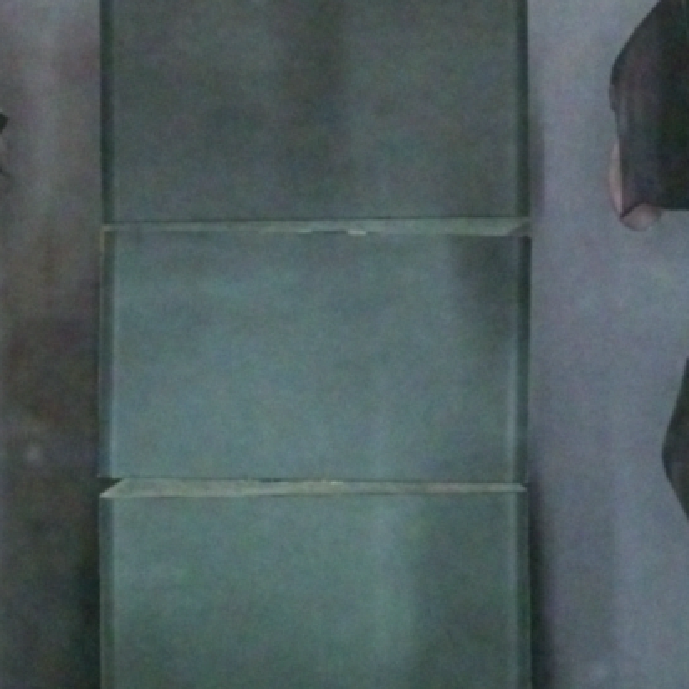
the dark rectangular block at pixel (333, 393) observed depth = 10 cm
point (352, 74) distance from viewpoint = 10 cm
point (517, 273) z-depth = 10 cm
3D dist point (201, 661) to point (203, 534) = 1 cm
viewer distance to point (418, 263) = 10 cm
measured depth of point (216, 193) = 10 cm
